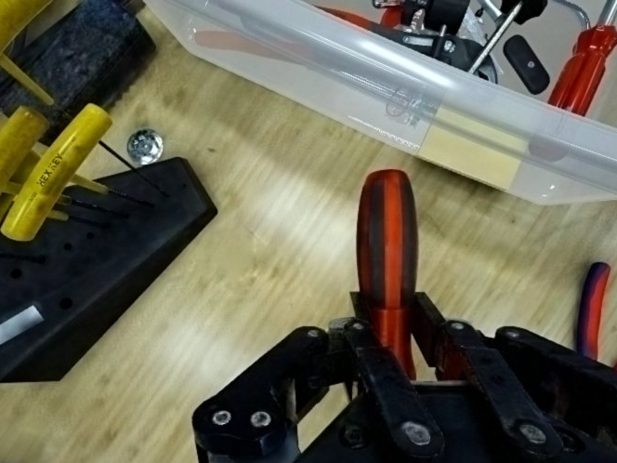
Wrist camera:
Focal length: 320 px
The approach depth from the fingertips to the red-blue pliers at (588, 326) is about 0.065 metres.
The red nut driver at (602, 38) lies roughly 0.269 metres from the fingertips.
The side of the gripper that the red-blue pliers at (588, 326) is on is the right.
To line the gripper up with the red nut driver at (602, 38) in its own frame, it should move 0.174 metres right and 0.164 metres up.
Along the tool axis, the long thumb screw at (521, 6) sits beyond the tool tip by 0.140 metres.
